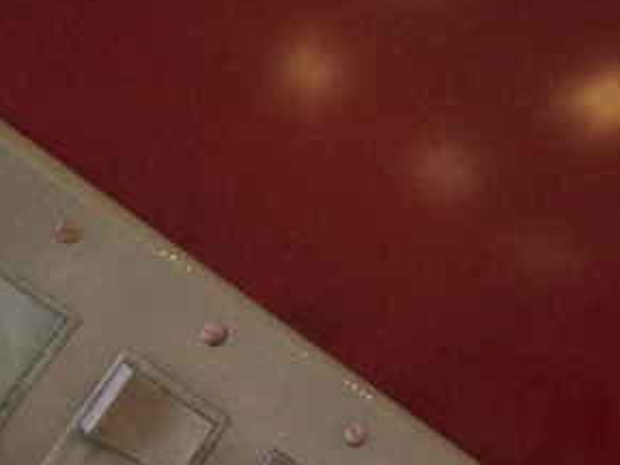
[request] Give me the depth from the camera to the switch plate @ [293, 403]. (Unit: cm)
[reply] Looks like 17.6 cm.
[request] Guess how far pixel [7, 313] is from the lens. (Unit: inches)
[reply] 6.2 in, roughly.
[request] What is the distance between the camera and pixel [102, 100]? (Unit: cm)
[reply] I'd say 17.9 cm.
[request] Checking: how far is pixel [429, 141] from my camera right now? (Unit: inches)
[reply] Approximately 8.0 in.
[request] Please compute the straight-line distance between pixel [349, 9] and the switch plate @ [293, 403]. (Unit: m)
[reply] Straight line: 0.115 m.
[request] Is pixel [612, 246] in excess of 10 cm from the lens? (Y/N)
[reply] Y
